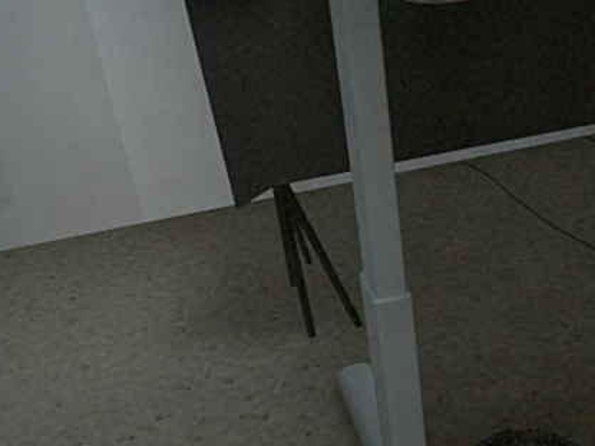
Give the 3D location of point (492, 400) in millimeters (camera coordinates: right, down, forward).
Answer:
(327, 298, 1502)

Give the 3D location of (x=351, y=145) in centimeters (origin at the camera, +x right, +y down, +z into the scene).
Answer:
(6.4, -8.8, 106.1)

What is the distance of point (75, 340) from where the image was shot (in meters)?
1.850

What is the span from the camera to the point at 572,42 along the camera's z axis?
144.4 centimetres

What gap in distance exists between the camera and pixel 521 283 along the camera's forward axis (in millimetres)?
1791

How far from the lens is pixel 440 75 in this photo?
1435 millimetres

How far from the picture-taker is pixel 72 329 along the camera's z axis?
6.193 feet

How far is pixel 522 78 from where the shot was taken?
1459mm

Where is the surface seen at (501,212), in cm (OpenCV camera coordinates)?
(46.2, -2.4, 204.7)

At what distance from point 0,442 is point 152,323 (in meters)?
0.370

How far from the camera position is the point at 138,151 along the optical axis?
216.4 centimetres

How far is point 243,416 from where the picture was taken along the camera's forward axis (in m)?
1.570

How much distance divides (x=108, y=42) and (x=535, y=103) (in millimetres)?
979

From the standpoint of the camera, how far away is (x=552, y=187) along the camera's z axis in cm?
211.9
